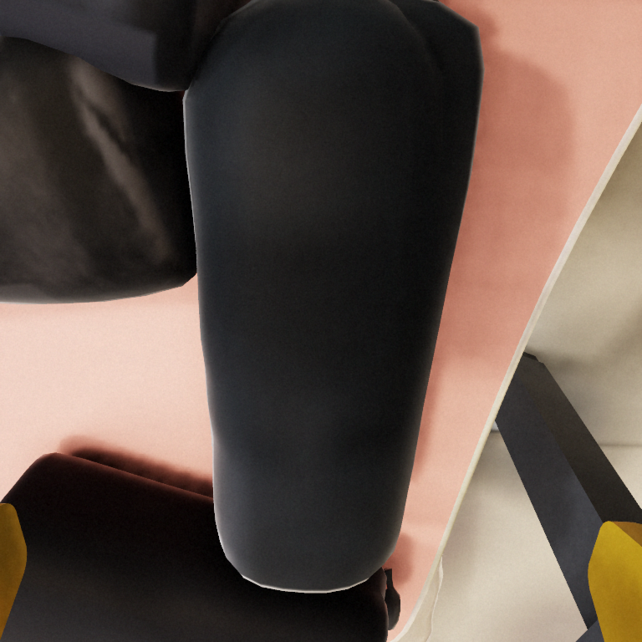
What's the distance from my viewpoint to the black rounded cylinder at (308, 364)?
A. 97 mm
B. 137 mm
B
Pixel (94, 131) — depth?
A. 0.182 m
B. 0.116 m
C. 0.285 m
B
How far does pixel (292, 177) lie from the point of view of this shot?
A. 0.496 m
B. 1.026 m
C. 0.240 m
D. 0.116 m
D
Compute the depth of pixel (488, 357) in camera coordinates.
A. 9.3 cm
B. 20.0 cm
B
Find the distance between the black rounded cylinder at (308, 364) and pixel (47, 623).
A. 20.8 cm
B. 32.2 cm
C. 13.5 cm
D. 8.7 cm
C
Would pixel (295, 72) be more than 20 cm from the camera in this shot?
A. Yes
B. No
B
